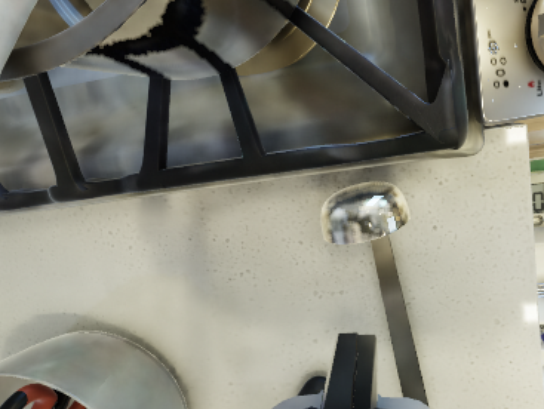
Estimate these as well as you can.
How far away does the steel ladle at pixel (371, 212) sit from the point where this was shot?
approximately 6.9 inches

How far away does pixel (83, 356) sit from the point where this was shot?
approximately 12.5 inches

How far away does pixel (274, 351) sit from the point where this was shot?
approximately 11.9 inches

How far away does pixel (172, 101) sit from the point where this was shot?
approximately 11.7 inches

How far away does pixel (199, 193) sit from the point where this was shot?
approximately 11.3 inches

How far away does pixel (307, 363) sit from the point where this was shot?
approximately 11.5 inches

